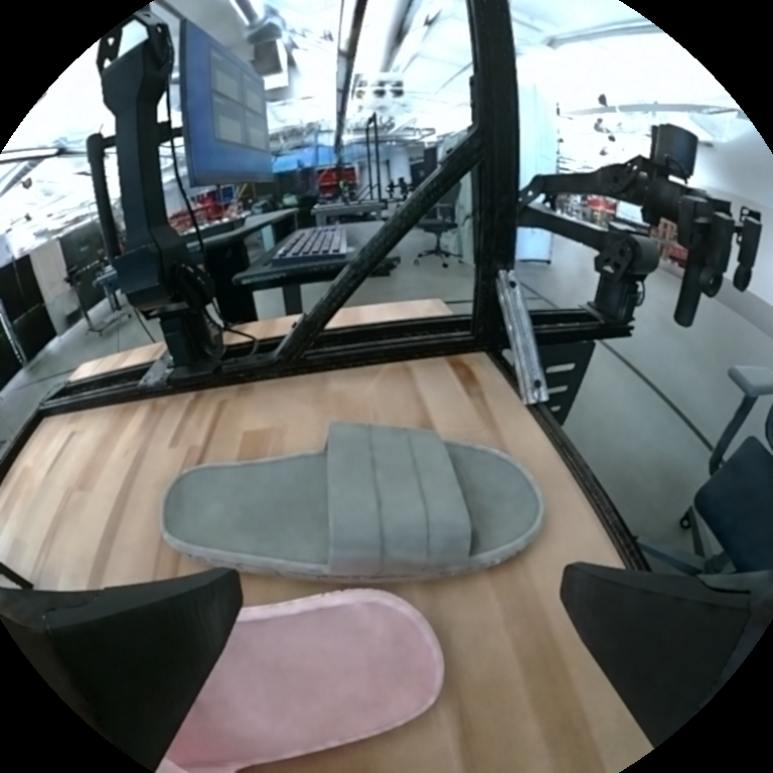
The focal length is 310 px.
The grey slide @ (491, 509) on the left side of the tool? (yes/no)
no

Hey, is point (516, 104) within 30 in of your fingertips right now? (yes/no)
yes

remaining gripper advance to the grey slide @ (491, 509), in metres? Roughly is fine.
0.12 m

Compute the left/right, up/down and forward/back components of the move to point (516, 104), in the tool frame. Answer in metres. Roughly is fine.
0.12 m right / 0.33 m up / 0.09 m forward

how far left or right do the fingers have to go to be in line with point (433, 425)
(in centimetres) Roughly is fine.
4 cm right

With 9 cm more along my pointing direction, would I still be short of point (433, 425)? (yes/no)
yes

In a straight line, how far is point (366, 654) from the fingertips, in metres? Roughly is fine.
0.08 m

